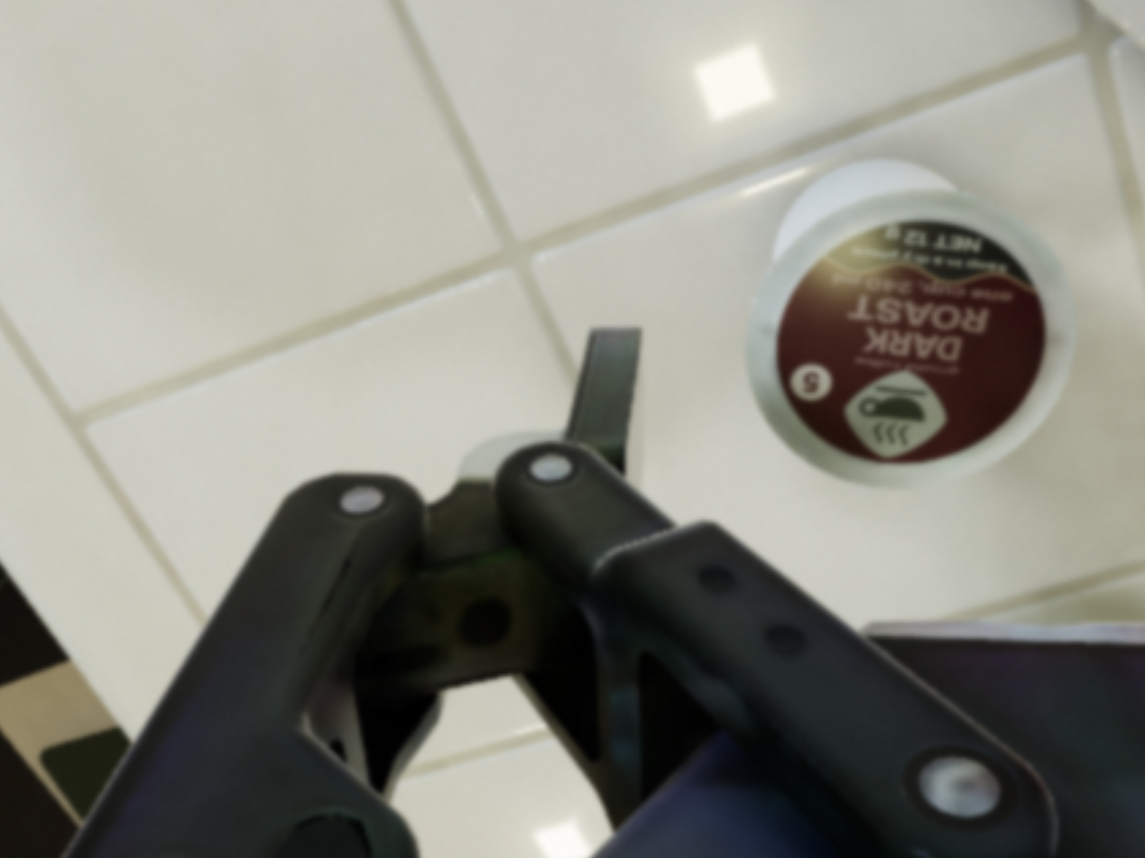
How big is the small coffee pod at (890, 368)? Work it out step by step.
True size ≈ 5.0 cm
Edges: (836, 478), (977, 197)
Size in the image = √((977 − 836)² + (478 − 197)²) = 314 px
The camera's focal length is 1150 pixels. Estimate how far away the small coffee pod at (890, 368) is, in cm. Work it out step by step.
Depth = focal length × true size ÷ size in the image = 1150 × 5.0 ÷ 314 = 18.3 cm
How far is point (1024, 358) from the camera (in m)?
0.176
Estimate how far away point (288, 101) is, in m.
0.213
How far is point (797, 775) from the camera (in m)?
0.077
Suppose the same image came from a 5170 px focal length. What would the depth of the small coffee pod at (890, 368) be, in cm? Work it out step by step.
Depth = focal length × true size ÷ size in the image = 5170 × 5.0 ÷ 314 = 82.3 cm
